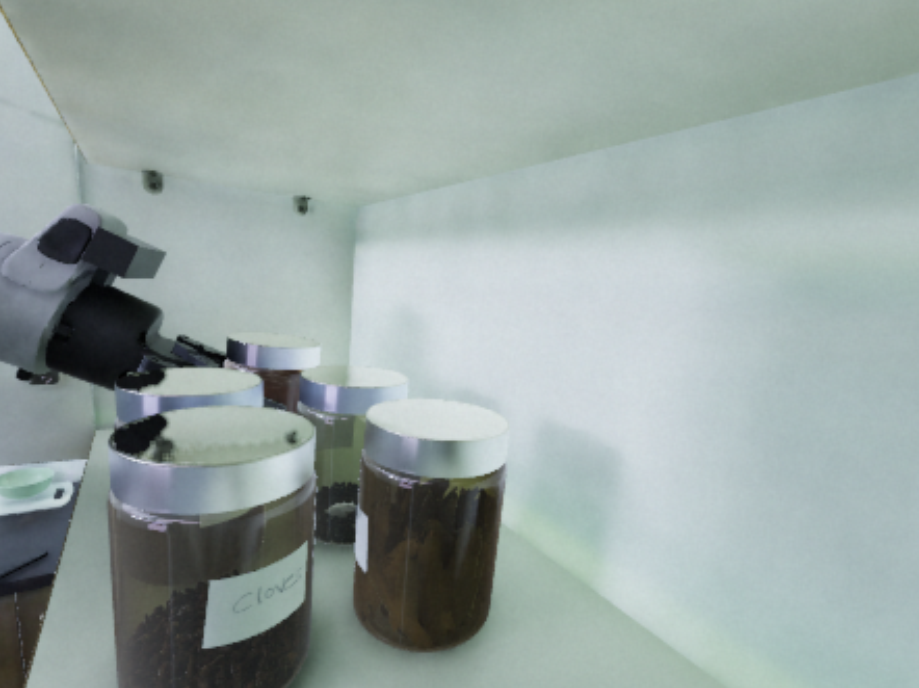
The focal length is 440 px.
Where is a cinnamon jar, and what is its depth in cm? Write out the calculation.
Position in the image: (435, 603)
Edge pixels: (356, 548), (496, 560)
Apparent size = √((496 - 356)² + (560 - 548)²) = 141 px
Actual size ≈ 7.4 cm
Depth = focal length × actual size / apparent size = 440 × 7.4 / 141 = 23.1 cm
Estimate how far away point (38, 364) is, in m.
0.32
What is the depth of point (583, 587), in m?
0.29
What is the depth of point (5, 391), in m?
0.43
